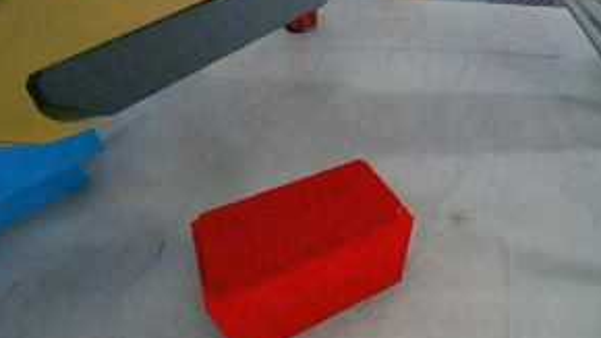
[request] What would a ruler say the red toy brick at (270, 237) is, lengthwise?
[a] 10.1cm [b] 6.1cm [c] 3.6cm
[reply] [b]
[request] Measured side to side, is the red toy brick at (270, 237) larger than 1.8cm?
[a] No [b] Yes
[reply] [b]
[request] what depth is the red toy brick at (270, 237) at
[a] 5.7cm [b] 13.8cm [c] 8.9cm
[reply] [c]
